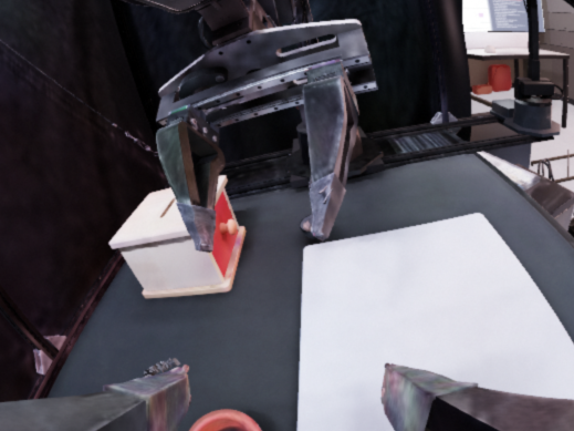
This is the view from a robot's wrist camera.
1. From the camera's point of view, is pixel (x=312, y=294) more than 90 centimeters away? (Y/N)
N
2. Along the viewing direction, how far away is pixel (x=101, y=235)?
51.4 centimeters
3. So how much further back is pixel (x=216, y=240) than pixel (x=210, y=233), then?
22.8 centimeters
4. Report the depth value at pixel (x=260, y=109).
19.7 centimeters
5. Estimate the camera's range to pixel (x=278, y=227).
51.4 centimeters
